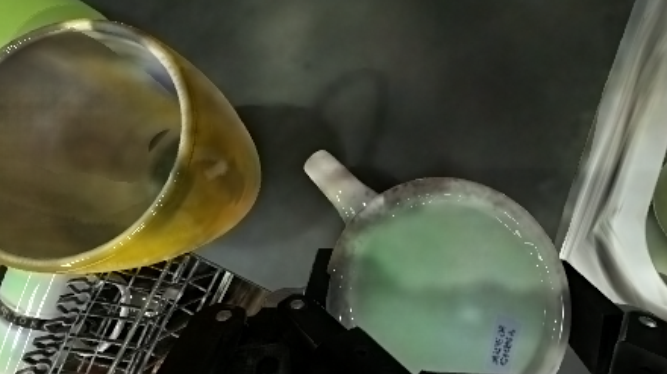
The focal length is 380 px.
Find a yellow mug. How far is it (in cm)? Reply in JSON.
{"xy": [132, 183], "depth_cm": 20.9}
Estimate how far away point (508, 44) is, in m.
0.244
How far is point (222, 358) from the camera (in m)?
0.088
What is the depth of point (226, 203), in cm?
15.3
